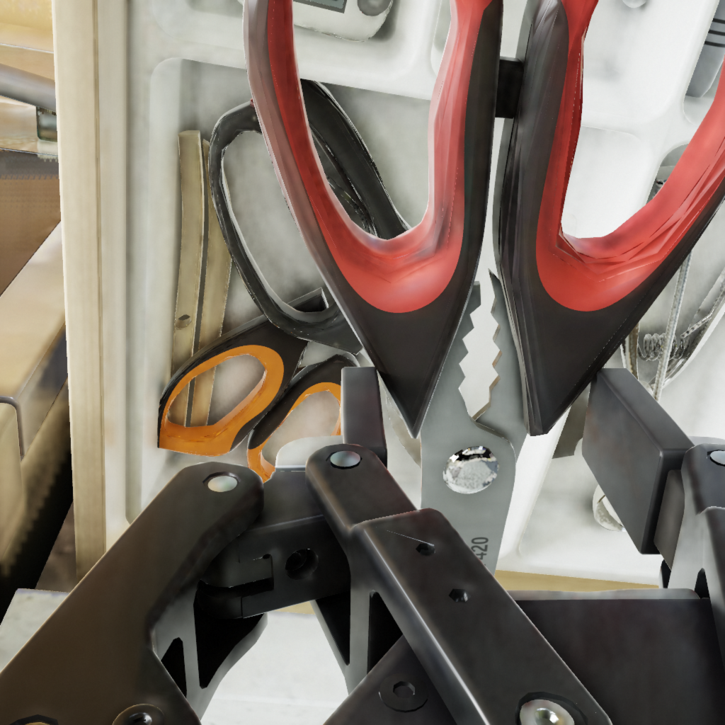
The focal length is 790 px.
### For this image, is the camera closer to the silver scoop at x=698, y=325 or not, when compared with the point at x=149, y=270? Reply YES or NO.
NO

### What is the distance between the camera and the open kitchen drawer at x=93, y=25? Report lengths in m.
Close to 0.224 m.

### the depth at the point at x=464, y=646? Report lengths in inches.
About 3.2 in from the camera.

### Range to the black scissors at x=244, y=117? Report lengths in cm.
Roughly 28.9 cm from the viewpoint.

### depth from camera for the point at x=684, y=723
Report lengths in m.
0.081 m from the camera.

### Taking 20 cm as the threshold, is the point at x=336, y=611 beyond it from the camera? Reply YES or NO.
NO

